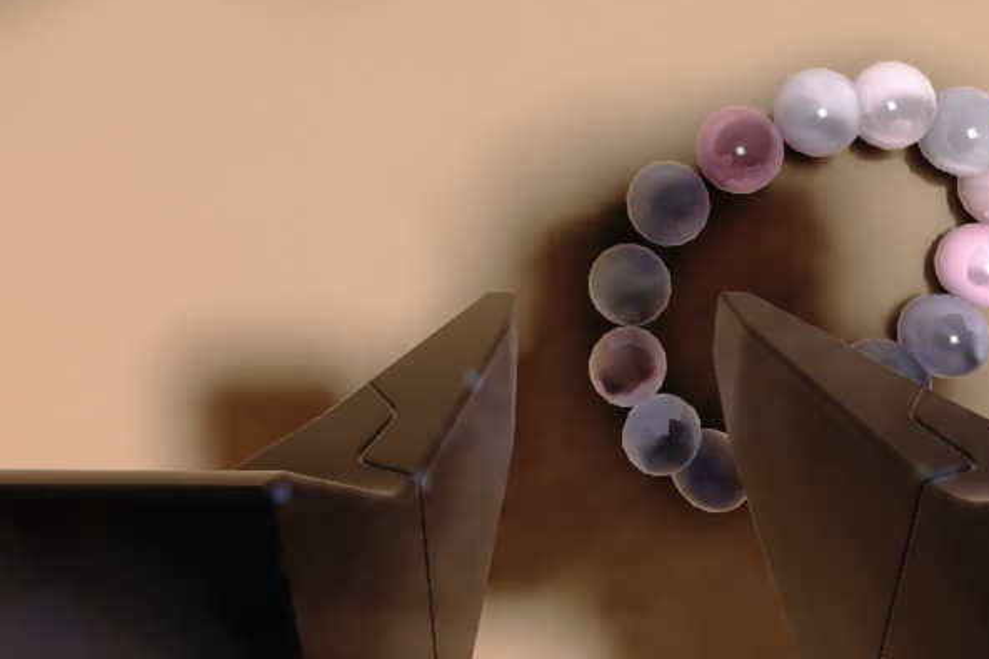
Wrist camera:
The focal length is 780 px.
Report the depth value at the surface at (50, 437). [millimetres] 149
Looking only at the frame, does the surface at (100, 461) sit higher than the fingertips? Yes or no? no
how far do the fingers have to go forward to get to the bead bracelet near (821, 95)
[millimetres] 19
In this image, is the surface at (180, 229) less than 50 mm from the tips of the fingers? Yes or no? no
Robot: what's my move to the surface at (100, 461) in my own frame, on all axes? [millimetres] left 96, down 43, forward 21
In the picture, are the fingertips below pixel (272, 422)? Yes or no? no
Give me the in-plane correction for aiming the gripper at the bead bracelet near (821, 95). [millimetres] right 31, up 29
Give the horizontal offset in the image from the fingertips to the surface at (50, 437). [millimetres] left 105
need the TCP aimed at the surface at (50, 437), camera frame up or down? down
